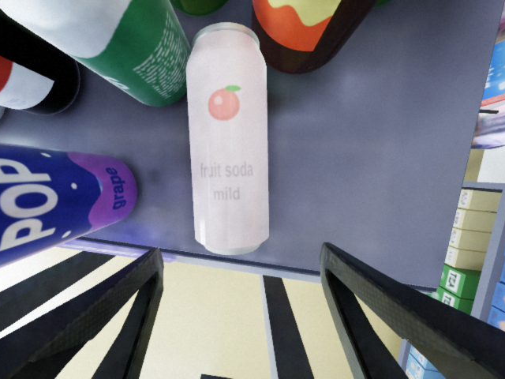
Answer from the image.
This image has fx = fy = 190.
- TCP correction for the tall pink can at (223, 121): Left by 0.9 cm, up by 6.1 cm.
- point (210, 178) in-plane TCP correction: Left by 1.7 cm, up by 2.9 cm.
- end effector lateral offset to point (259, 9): Right by 1.2 cm.
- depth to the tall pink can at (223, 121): 11.3 cm.
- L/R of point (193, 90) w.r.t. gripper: Left.
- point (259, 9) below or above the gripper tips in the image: Above.
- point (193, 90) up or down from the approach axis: Up.
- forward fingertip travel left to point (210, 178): 3.7 cm.
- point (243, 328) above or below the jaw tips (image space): Below.
